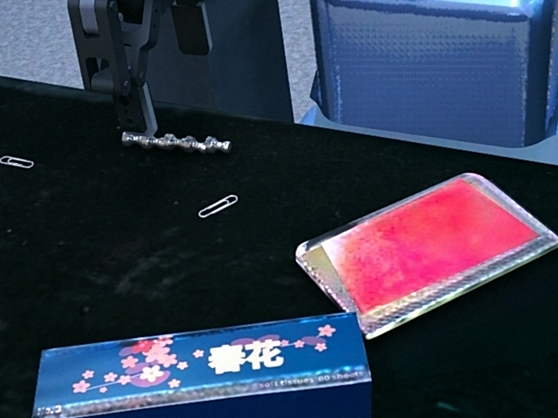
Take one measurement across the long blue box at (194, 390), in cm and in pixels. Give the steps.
Real size ≈ 16.0 cm
Endpoints: (33, 411), (369, 369)
Apparent size = √((369 − 33)² + (411 − 369)²) = 339 px
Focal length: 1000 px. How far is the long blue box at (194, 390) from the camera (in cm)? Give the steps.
Distance from the camera = focal length × real size ÷ apparent size = 1000 × 16.0 ÷ 339 = 47.2 cm
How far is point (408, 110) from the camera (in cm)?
87.8
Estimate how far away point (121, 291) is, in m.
0.58
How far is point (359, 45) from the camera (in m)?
0.85
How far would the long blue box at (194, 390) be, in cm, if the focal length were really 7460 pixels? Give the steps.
Distance from the camera = focal length × real size ÷ apparent size = 7460 × 16.0 ÷ 339 = 352.1 cm
